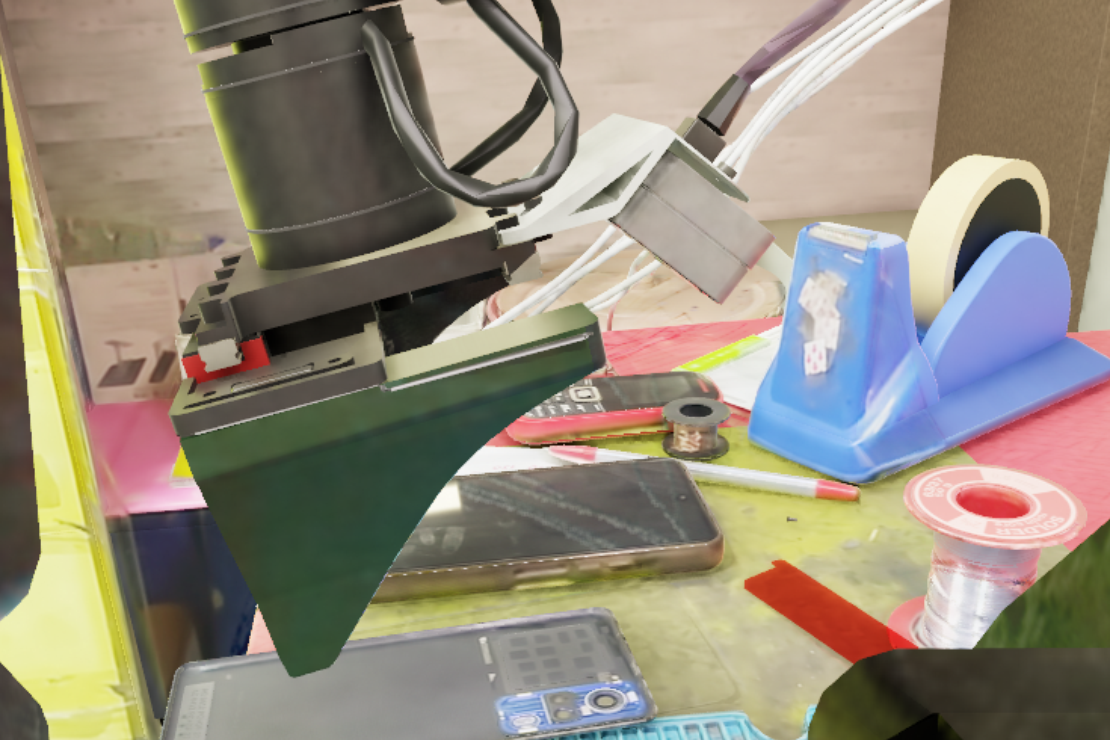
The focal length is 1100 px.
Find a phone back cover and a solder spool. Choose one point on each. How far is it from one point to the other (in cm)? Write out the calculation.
Phone back cover: pixel (317, 722), depth ≈ 35.3 cm
Solder spool: pixel (1008, 526), depth ≈ 34.1 cm
Difference in the image plane ≈ 22.4 cm
Depth difference = 35.3 - 34.1 = 1.2 cm
Distance = √(difference in the image plane² + depth difference²) = √(22.4² + 1.2²) = 22.4 cm
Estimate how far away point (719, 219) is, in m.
0.287
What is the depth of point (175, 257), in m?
0.966
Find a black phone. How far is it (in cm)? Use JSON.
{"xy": [536, 539], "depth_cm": 43.2}
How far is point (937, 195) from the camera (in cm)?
51.8
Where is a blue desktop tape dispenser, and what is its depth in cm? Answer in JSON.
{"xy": [974, 364], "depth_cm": 52.8}
